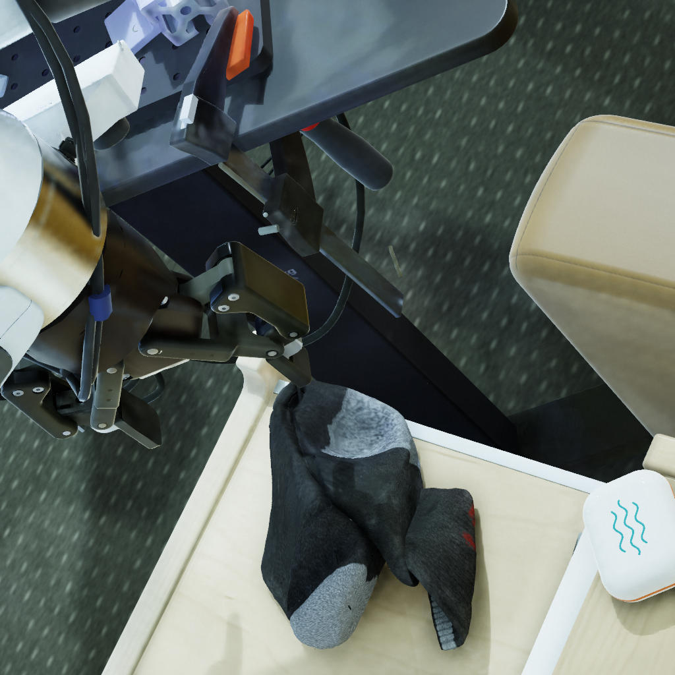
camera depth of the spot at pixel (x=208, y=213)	127 cm
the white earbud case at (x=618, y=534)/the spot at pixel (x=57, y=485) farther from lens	the spot at pixel (x=57, y=485)
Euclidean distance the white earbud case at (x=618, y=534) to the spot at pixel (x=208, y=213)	54 cm
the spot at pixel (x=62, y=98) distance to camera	73 cm
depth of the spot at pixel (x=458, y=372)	158 cm
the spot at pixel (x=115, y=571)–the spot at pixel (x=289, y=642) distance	102 cm
